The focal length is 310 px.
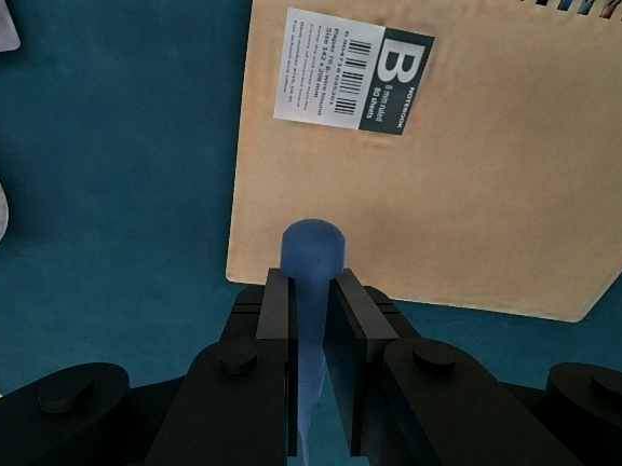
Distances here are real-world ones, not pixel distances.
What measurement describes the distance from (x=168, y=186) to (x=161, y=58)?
54 mm

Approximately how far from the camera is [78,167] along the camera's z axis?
0.135 metres

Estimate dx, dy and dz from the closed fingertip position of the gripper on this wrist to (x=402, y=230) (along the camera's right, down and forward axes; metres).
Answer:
(0.046, -0.022, 0.082)

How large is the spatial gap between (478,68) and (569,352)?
0.200 meters

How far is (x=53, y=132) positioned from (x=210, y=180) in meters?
0.072

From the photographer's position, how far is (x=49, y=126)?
0.413 ft

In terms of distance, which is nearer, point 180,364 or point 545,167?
point 545,167

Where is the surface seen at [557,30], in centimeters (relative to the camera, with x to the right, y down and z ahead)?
(9.0, -7.5, 12.2)

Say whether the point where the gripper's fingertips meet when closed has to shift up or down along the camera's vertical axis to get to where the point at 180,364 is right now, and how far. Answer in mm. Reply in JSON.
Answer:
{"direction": "down", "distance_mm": 69}

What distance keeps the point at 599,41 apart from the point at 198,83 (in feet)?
0.509

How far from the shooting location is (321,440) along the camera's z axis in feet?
0.829

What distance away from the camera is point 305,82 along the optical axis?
12.3 centimetres

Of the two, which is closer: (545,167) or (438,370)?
(438,370)

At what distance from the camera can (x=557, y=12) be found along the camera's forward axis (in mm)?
119

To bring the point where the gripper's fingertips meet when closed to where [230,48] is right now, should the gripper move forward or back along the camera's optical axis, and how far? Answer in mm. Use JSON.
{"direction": "forward", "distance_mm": 41}

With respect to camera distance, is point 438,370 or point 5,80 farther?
point 5,80

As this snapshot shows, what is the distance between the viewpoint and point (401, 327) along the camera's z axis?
6.0 cm

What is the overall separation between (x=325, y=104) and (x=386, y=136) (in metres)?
0.030

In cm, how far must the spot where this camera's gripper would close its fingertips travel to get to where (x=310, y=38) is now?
10.1

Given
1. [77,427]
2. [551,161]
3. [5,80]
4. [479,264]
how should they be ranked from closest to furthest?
1. [77,427]
2. [5,80]
3. [551,161]
4. [479,264]

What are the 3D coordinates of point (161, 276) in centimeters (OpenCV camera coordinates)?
(-8.6, 2.5, 16.7)

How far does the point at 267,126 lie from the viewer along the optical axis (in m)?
0.130

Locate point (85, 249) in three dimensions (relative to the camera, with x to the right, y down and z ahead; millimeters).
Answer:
(-123, 9, 155)

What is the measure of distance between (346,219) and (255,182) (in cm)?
4.8

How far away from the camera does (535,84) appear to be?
5.17 inches

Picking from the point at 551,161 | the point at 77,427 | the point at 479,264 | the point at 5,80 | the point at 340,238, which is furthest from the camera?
the point at 479,264

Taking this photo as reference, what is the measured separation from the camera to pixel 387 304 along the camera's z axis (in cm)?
7.0
